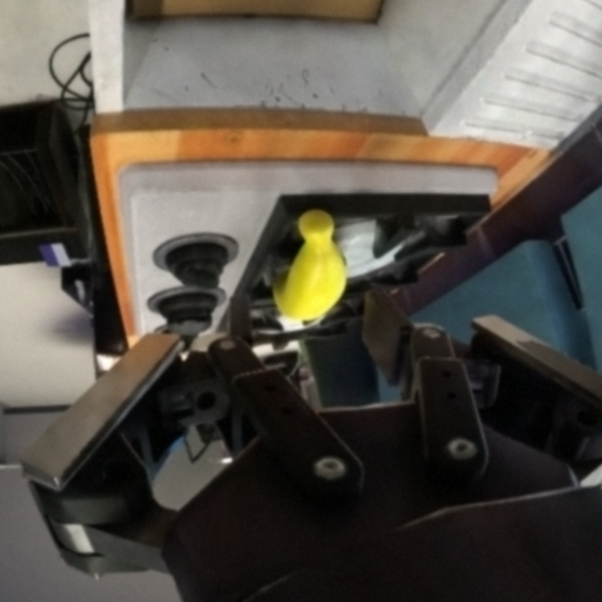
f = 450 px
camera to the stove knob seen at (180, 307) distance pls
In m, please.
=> 0.302m
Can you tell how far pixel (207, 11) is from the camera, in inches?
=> 7.6in
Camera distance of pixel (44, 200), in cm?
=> 95.6cm
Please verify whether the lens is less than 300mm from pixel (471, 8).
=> Yes
